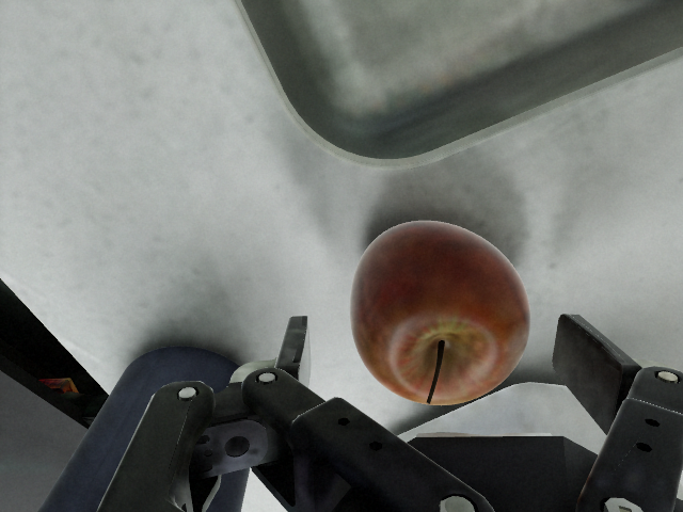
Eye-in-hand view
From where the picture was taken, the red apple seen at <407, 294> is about 14.1 centimetres away.
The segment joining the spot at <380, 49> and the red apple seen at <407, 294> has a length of 21.0 centimetres.
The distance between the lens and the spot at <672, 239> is 18.7 centimetres.
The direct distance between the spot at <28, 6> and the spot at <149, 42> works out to 4.0 centimetres.
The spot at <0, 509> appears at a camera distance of 35.1 centimetres.
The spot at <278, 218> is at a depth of 18.5 centimetres.
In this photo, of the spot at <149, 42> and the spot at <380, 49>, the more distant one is the spot at <380, 49>.
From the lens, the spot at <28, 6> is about 15.0 centimetres away.
